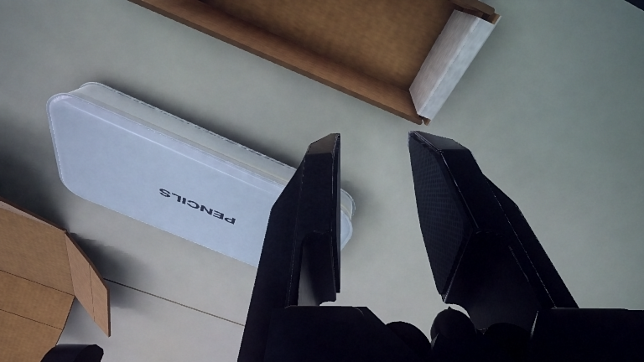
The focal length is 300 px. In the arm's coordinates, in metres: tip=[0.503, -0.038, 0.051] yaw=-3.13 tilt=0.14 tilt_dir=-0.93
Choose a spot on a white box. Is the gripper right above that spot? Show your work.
White box: at (96, 147)
Spot straight below the gripper: (373, 75)
Offset right in the picture ≈ -0.170 m
Offset up in the picture ≈ -0.030 m
Picture right, in the arm's axes = (cos(yaw), sin(yaw)) = (cos(-3.13), sin(-3.13)) = (-1.000, -0.012)
Picture up, in the arm's axes = (-sin(yaw), cos(yaw)) = (0.012, -1.000)
Move = offset right * picture right + offset up * picture up = -0.170 * (-1.000, -0.012) + (-0.030) * (0.012, -1.000) = (0.170, 0.032) m
Goal = tip + move = (0.503, -0.038) + (0.170, 0.032) = (0.673, -0.006) m
Length of the move = sqrt(0.170^2 + 0.032^2) = 0.173 m
Lined up (within 0.02 m)? 0.173 >= 0.02, so no
